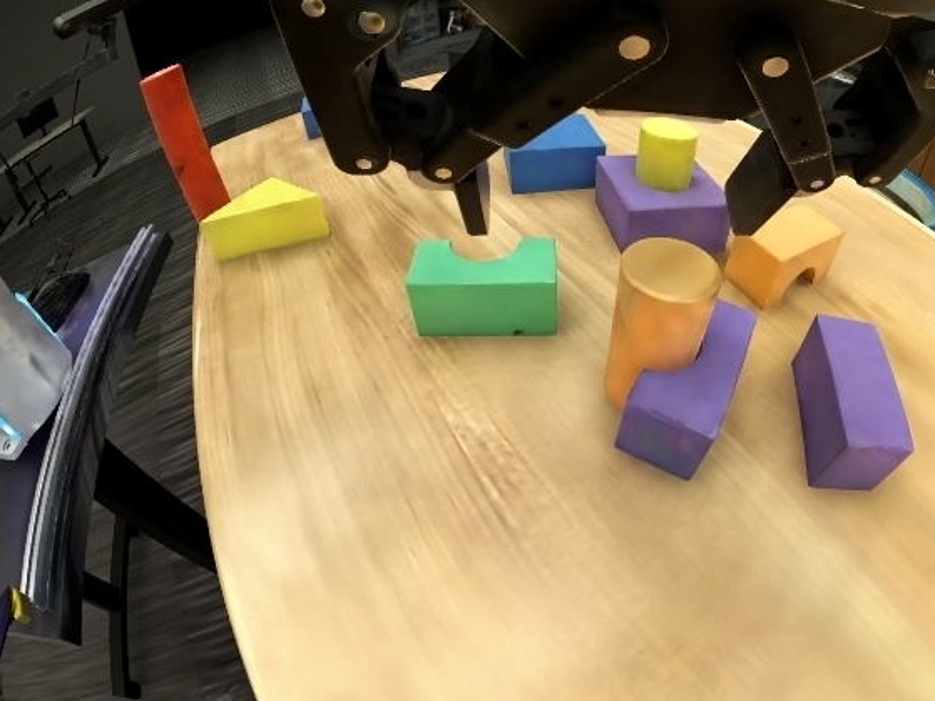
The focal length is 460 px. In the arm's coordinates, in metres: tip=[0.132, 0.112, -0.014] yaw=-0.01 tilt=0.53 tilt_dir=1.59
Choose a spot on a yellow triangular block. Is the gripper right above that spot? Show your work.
Yellow triangular block: at (263, 206)
Where the gripper would land: (593, 370)
Offset right in the image ≈ -0.223 m
Offset up in the image ≈ 0.119 m
Image right, in the arm's axes = (cos(yaw), sin(yaw)) = (cos(-0.01), sin(-0.01)) = (1.000, -0.010)
Image up, in the arm's axes = (-sin(yaw), cos(yaw)) = (0.010, 1.000)
Move = offset right * image right + offset up * image up = -0.223 * (1.000, -0.010) + 0.119 * (0.010, 1.000) = (-0.222, 0.121) m
Target = tip + move = (0.132, 0.112) + (-0.222, 0.121) = (-0.090, 0.233) m
Distance to move = sqrt((-0.222)^2 + 0.121^2) = 0.253 m
Lined up (within 0.02 m)? 0.253 >= 0.02, so no
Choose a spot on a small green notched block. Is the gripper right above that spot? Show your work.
Small green notched block: at (499, 310)
Where the gripper would land: (593, 370)
Offset right in the image ≈ -0.046 m
Offset up in the image ≈ 0.025 m
Image right, in the arm's axes = (cos(yaw), sin(yaw)) = (cos(-0.01), sin(-0.01)) = (1.000, -0.010)
Image up, in the arm's axes = (-sin(yaw), cos(yaw)) = (0.010, 1.000)
Move = offset right * image right + offset up * image up = -0.046 * (1.000, -0.010) + 0.025 * (0.010, 1.000) = (-0.046, 0.025) m
Target = tip + move = (0.132, 0.112) + (-0.046, 0.025) = (0.086, 0.137) m
Distance to move = sqrt((-0.046)^2 + 0.025^2) = 0.052 m
Lined up (within 0.02 m)? 0.052 >= 0.02, so no
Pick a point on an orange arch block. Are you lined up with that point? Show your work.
Orange arch block: at (776, 245)
Where the gripper would land: (593, 370)
Offset right in the image ≈ 0.111 m
Offset up in the image ≈ 0.052 m
Image right, in the arm's axes = (cos(yaw), sin(yaw)) = (cos(-0.01), sin(-0.01)) = (1.000, -0.010)
Image up, in the arm's axes = (-sin(yaw), cos(yaw)) = (0.010, 1.000)
Move = offset right * image right + offset up * image up = 0.111 * (1.000, -0.010) + 0.052 * (0.010, 1.000) = (0.112, 0.051) m
Target = tip + move = (0.132, 0.112) + (0.112, 0.051) = (0.244, 0.163) m
Distance to move = sqrt(0.112^2 + 0.051^2) = 0.123 m
Lined up (within 0.02 m)? 0.123 >= 0.02, so no
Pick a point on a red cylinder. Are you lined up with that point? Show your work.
Red cylinder: at (168, 89)
Where the gripper would land: (593, 370)
Offset right in the image ≈ -0.300 m
Offset up in the image ≈ 0.149 m
Image right, in the arm's axes = (cos(yaw), sin(yaw)) = (cos(-0.01), sin(-0.01)) = (1.000, -0.010)
Image up, in the arm's axes = (-sin(yaw), cos(yaw)) = (0.010, 1.000)
Move = offset right * image right + offset up * image up = -0.300 * (1.000, -0.010) + 0.149 * (0.010, 1.000) = (-0.299, 0.152) m
Target = tip + move = (0.132, 0.112) + (-0.299, 0.152) = (-0.167, 0.264) m
Distance to move = sqrt((-0.299)^2 + 0.152^2) = 0.335 m
Lined up (within 0.02 m)? 0.335 >= 0.02, so no
